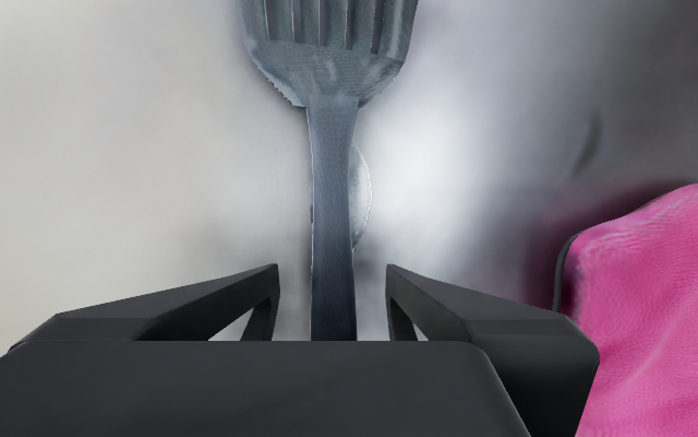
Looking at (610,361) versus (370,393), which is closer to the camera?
(370,393)

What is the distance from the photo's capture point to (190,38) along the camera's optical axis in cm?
15.2

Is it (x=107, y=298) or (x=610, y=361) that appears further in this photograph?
(x=107, y=298)

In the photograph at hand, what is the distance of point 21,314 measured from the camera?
14.6 cm

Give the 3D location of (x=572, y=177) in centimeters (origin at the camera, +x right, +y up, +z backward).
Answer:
(10.2, 1.9, -14.9)

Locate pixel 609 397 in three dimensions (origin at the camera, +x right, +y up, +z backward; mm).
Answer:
(92, -63, -115)

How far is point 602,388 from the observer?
11.4 cm

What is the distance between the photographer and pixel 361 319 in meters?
0.145

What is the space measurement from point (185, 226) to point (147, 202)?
2.1 centimetres

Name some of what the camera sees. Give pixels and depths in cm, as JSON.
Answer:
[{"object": "dark grey slotted spatula", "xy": [361, 80], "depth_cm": 13.8}]

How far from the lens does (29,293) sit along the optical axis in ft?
0.479

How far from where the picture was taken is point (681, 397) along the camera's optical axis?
0.124 metres

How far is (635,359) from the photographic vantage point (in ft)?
0.379

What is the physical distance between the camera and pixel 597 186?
14.8 centimetres

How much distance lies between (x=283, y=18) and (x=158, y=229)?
108 millimetres

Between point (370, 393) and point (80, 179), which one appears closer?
point (370, 393)

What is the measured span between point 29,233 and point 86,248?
1.06 inches

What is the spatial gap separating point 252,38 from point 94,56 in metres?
0.078
